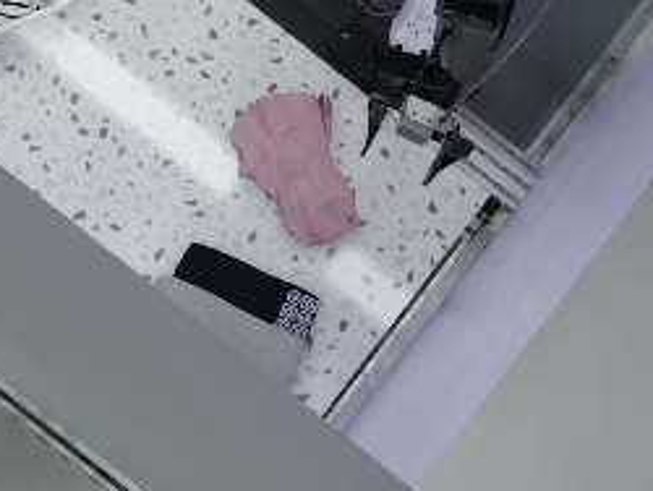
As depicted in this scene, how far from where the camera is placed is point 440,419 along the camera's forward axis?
1.551m

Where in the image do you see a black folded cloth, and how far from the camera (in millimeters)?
(275, 309), 2312 millimeters

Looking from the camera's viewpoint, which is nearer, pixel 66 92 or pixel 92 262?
pixel 92 262

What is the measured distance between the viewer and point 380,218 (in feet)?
7.859

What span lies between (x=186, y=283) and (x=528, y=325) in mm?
884

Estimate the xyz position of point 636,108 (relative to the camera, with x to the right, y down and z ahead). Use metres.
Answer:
(0.408, -0.182, 2.036)

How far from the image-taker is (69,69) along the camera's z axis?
234.5 centimetres

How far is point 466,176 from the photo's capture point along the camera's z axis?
2.440 m

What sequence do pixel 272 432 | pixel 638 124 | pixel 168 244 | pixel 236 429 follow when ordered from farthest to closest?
pixel 168 244 > pixel 638 124 > pixel 236 429 > pixel 272 432

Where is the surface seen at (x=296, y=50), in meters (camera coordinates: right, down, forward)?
(-0.049, -0.314, 2.428)

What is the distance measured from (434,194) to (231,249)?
343 mm

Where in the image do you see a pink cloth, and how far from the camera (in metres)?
(299, 150), 2.329 metres

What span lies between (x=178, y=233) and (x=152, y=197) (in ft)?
0.231

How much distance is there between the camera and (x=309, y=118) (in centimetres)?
234.2

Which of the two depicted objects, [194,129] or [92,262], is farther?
[194,129]

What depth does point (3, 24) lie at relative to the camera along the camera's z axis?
2.230m

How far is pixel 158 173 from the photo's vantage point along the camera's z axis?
2.337 meters

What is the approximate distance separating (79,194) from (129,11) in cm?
31.3

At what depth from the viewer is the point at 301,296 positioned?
7.626 ft
